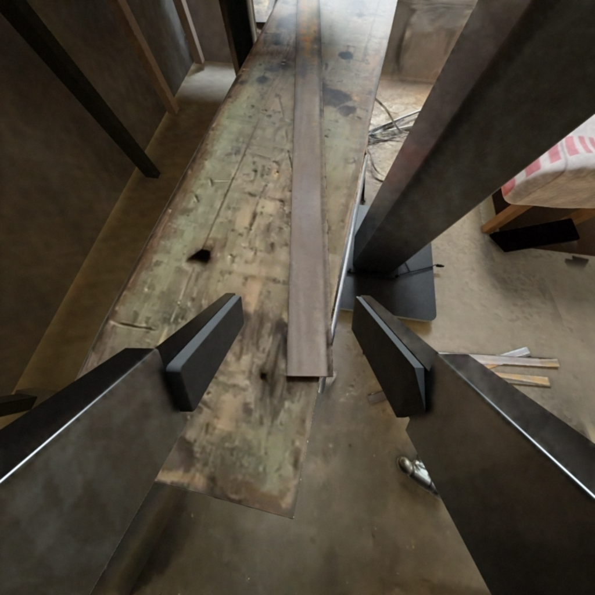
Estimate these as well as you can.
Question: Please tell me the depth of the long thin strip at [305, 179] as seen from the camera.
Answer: Around 155mm.

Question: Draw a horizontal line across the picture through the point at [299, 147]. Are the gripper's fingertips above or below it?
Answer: The gripper's fingertips appear below the point at [299, 147] in the picture.

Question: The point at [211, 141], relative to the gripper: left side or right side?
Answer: Left!

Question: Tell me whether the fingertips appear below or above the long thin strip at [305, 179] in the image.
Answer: The fingertips appear below the long thin strip at [305, 179] in the image.

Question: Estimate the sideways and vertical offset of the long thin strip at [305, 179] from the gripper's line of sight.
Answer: Correction is 6mm right and 74mm up.

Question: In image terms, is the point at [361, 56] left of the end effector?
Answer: No

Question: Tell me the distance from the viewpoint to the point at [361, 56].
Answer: It's 208mm away.

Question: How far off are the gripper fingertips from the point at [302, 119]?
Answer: 209mm from the fingertips.

